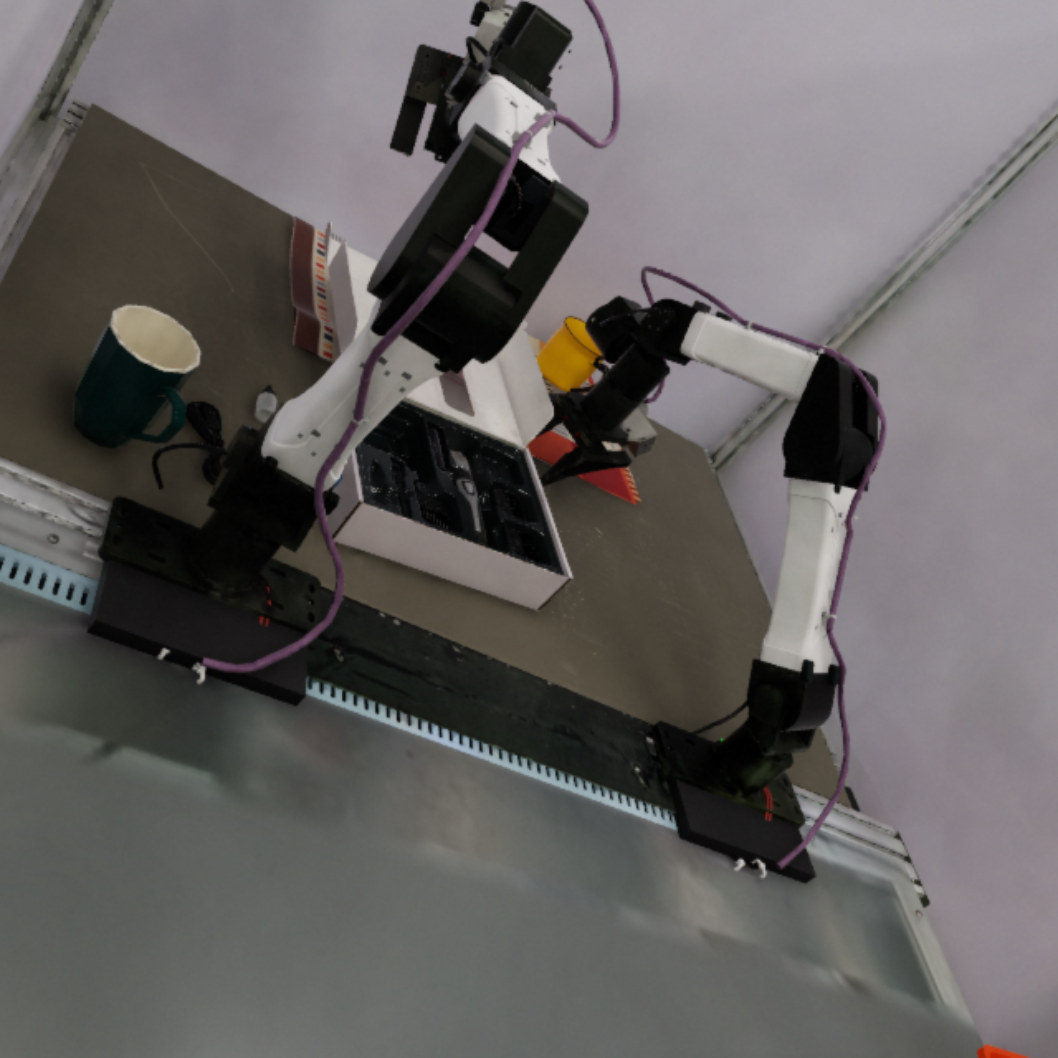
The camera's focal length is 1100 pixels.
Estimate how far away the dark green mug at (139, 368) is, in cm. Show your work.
Physical size ≈ 12.8 cm
Endpoints: (120, 447), (154, 309)
Size in the image = √((154 - 120)² + (447 - 309)²) = 142 px
Depth = focal length · physical size / size in the image = 1100 · 12.8 / 142 = 99.2 cm
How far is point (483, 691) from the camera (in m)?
1.056
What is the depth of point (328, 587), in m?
1.033
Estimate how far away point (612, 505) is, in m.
1.520
